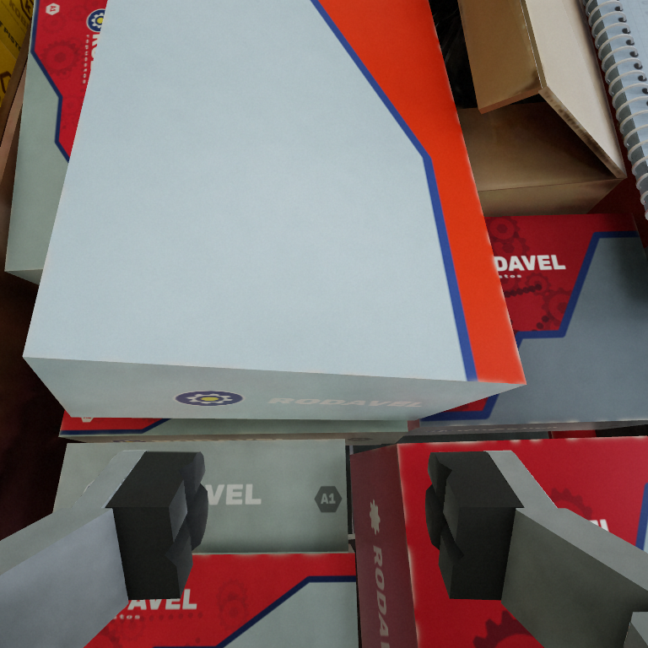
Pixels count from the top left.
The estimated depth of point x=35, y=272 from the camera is 6.4 in.
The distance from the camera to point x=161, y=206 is 3.8 in.
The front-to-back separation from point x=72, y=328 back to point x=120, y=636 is 2.1 in.
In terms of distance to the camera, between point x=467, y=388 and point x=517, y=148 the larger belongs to point x=517, y=148.
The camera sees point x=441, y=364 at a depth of 4.3 in.
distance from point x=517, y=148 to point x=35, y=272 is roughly 8.2 in
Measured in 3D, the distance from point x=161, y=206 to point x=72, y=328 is 1.4 in.
